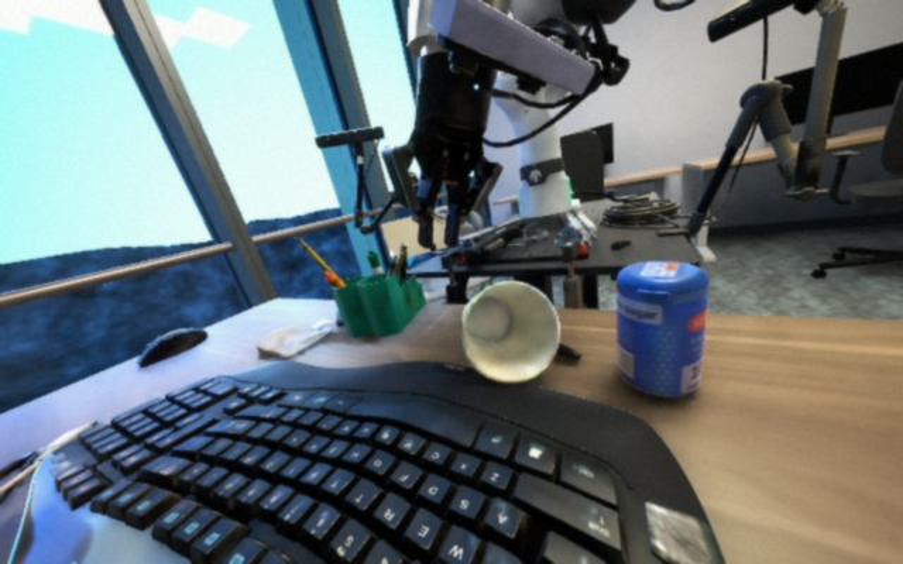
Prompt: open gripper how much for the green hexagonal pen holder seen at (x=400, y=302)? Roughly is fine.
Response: 10cm.

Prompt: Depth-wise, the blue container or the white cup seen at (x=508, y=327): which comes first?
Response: The blue container.

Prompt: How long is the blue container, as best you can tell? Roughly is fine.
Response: 10cm.

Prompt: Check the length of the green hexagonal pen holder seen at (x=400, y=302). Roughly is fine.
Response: 14cm.

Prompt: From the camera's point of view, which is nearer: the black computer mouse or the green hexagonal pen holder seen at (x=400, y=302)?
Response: The green hexagonal pen holder.

